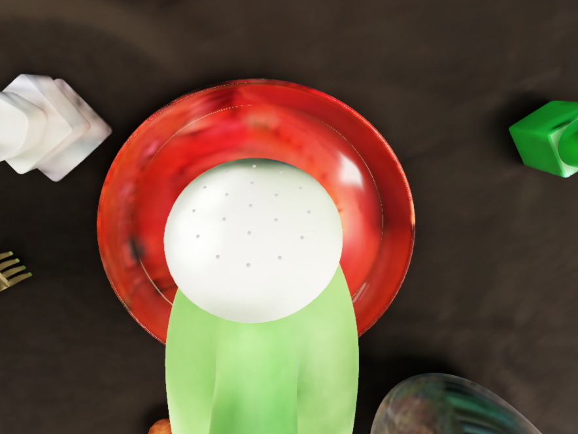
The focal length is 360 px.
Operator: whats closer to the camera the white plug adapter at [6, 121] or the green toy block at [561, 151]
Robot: Should be the white plug adapter.
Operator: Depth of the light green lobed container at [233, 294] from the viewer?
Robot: The camera is 6.3 centimetres from the light green lobed container at [233, 294].
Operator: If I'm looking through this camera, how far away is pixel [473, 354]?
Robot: The camera is 29.8 centimetres from pixel [473, 354].
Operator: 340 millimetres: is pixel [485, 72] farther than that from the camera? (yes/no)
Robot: no
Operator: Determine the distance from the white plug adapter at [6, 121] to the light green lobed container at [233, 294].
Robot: roughly 18.0 centimetres
